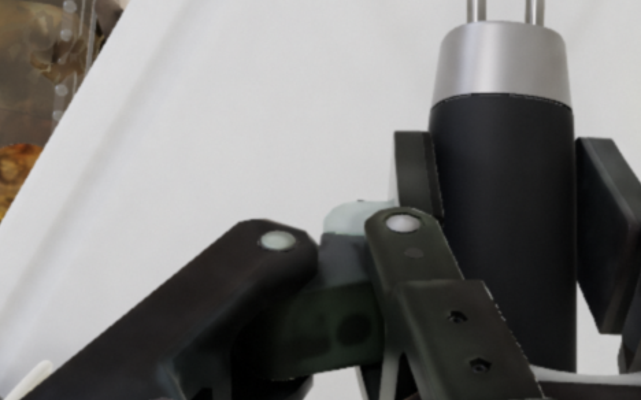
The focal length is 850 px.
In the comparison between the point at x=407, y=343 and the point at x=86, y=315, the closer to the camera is the point at x=407, y=343.
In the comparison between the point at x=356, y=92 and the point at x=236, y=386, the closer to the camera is the point at x=236, y=386.
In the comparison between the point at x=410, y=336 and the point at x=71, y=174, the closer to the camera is the point at x=410, y=336.
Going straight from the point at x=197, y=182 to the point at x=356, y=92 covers 5.8 centimetres.
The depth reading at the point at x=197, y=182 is 27.7 centimetres.
